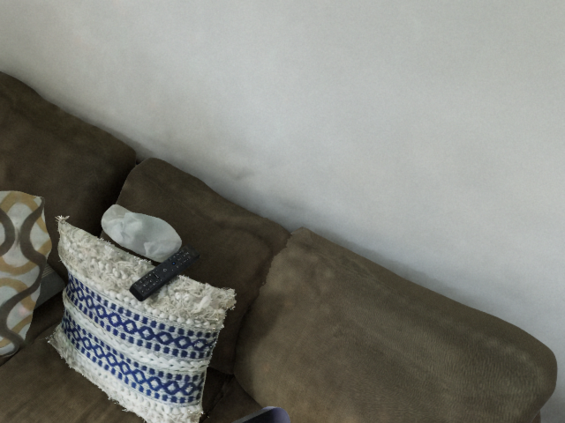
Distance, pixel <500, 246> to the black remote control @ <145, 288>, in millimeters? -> 822
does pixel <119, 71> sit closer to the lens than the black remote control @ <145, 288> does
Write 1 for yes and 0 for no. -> 0
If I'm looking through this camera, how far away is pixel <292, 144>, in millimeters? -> 1115
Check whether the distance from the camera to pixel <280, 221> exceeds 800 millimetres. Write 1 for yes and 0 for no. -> 1
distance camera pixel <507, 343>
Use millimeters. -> 965
